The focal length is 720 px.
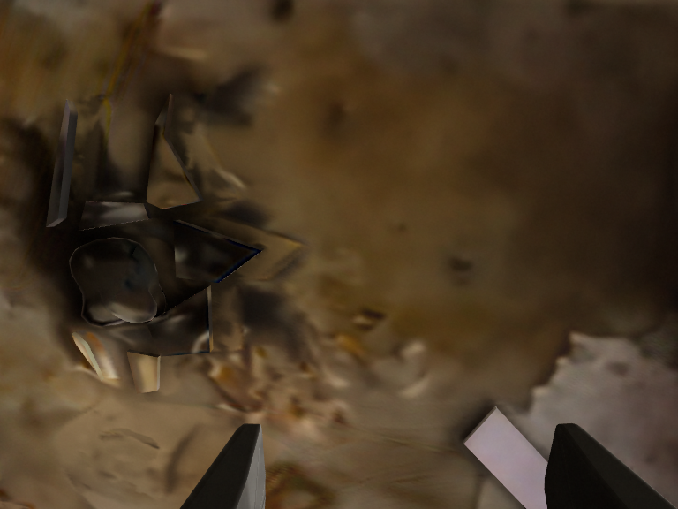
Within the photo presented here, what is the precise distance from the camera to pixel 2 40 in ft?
0.85

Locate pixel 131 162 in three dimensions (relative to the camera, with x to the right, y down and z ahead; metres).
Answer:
(-0.075, -0.034, 0.264)

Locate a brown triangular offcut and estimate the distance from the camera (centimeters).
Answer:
[166, 191], 25.6 centimeters

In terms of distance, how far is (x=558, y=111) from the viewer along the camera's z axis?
0.862 ft

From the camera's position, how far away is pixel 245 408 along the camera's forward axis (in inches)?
10.64

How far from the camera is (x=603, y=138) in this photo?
0.864 ft

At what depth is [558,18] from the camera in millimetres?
260

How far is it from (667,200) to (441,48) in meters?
0.10

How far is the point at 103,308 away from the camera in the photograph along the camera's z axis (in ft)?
0.85

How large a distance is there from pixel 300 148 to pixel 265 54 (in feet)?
0.12

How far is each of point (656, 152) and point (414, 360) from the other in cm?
11.6

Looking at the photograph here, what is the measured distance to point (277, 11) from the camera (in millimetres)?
260

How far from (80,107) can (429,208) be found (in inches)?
5.19

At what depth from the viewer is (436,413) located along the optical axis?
0.888 feet

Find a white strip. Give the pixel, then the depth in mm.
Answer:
[523, 476], 269 mm

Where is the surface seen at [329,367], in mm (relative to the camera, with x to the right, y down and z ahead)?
(-3, 42, 269)
